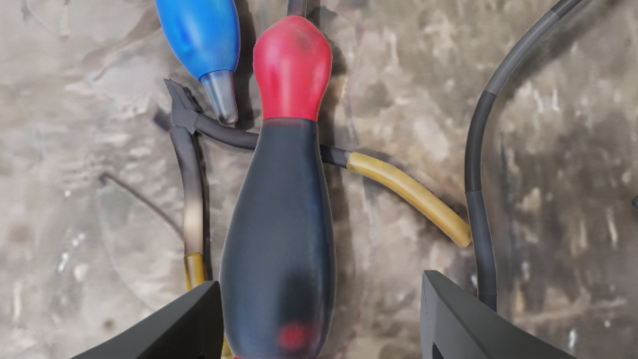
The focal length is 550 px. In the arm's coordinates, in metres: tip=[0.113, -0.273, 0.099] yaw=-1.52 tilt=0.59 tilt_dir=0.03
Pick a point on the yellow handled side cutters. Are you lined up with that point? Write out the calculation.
Yellow handled side cutters: at (182, 147)
Going straight down, the gripper lands at: (325, 290)
Offset right in the image ≈ -0.050 m
Offset up in the image ≈ 0.047 m
Image right, in the arm's axes = (cos(yaw), sin(yaw)) = (cos(-1.52), sin(-1.52)) = (0.051, -0.999)
Image up, in the arm's axes = (-sin(yaw), cos(yaw)) = (0.999, 0.051)
Move = offset right × image right + offset up × image up = -0.050 × (0.051, -0.999) + 0.047 × (0.999, 0.051) = (0.044, 0.052) m
New position = tip + move = (0.113, -0.273) + (0.044, 0.052) = (0.157, -0.221) m
Length of the move = √(0.044² + 0.052²) = 0.068 m
Lined up (within 0.02 m)? 0.068 ≥ 0.02, so no
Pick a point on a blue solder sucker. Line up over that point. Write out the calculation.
Blue solder sucker: at (205, 16)
Going straight down, the gripper lands at: (325, 290)
Offset right in the image ≈ -0.040 m
Offset up in the image ≈ 0.086 m
Image right, in the arm's axes = (cos(yaw), sin(yaw)) = (cos(-1.52), sin(-1.52)) = (0.051, -0.999)
Image up, in the arm's axes = (-sin(yaw), cos(yaw)) = (0.999, 0.051)
Move = offset right × image right + offset up × image up = -0.040 × (0.051, -0.999) + 0.086 × (0.999, 0.051) = (0.084, 0.044) m
New position = tip + move = (0.113, -0.273) + (0.084, 0.044) = (0.197, -0.229) m
Length of the move = √(0.084² + 0.044²) = 0.095 m
Lined up already (within 0.02 m)? 0.095 ≥ 0.02, so no
